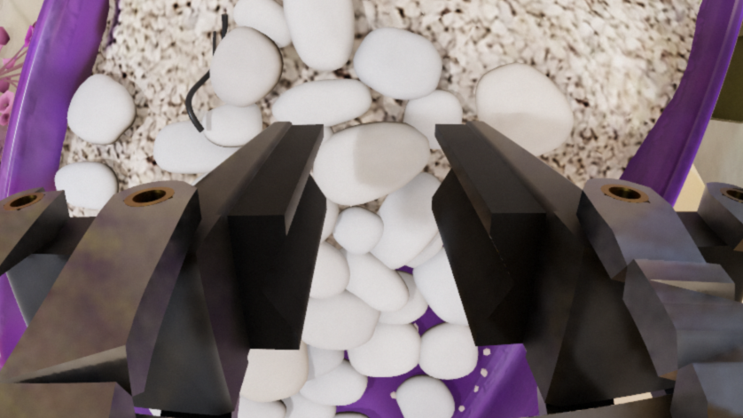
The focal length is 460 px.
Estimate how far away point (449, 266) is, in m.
0.174
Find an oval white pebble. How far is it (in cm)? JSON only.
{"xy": [315, 17], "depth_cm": 12.6}
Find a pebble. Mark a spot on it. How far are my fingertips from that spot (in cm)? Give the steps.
Where the fingertips would meet: at (379, 168), depth: about 10.9 cm
Pebble: at (391, 69), depth: about 13.5 cm
Forward = object depth - fingertip depth = 13.5 - 10.9 = 2.6 cm
Right of the fingertips: about 0.3 cm
Down from the fingertips: about -3.4 cm
Total distance = sqrt(forward^2 + right^2 + down^2) = sqrt(2.6^2 + 0.3^2 + (-3.4)^2) = 4.3 cm
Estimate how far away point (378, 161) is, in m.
0.144
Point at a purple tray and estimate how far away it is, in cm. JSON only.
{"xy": [722, 20], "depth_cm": 12.2}
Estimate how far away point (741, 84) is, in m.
0.586
